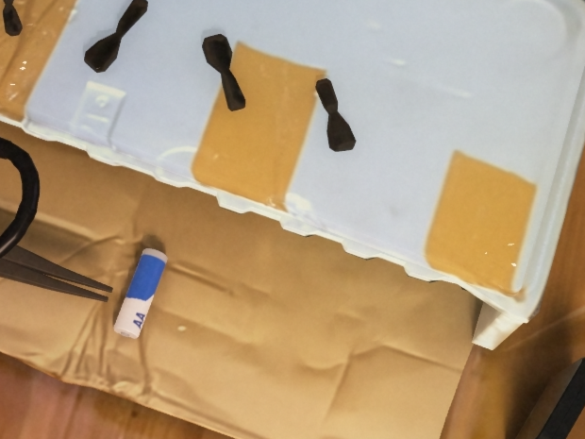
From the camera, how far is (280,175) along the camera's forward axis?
69.9 centimetres

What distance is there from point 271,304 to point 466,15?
0.196 meters

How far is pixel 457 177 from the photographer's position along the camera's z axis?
713 millimetres

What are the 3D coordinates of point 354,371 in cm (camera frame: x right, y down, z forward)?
(3.5, 8.5, 74.9)

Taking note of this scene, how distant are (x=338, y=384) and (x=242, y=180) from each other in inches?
5.22

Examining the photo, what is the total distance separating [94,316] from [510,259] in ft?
0.748

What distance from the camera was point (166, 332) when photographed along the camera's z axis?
29.09 inches

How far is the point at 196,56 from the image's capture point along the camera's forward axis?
0.714 m

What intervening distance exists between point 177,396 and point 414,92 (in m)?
0.208

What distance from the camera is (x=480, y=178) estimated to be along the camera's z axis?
715mm

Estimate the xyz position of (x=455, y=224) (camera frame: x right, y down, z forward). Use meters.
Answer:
(0.086, 0.002, 0.704)

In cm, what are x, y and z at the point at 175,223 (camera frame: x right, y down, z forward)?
(-6.6, 0.2, 76.2)

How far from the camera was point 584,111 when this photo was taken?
749mm

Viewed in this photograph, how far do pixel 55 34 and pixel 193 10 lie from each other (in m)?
0.076

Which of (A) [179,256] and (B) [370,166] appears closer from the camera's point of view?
(B) [370,166]

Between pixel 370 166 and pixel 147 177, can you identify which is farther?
pixel 147 177

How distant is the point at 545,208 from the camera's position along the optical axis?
0.727 metres

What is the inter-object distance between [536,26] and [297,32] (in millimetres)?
136

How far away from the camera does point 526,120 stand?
28.74 inches

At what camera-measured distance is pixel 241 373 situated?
2.416ft
